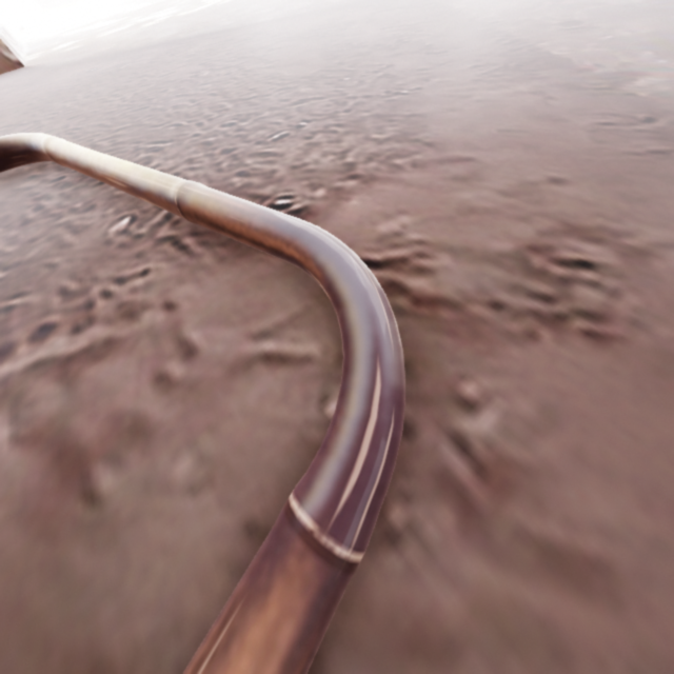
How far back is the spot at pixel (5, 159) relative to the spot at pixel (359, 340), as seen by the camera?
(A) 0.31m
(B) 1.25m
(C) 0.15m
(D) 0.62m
C
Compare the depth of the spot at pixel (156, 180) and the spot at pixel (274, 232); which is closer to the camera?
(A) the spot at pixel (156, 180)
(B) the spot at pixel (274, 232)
B
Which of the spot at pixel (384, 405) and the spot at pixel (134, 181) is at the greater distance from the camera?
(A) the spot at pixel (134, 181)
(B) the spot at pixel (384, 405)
A
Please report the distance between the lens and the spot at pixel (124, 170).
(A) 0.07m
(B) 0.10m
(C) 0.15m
C
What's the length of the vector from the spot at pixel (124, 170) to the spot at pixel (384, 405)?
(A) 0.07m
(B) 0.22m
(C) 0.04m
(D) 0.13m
B
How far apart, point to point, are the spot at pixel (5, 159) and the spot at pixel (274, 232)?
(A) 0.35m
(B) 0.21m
A
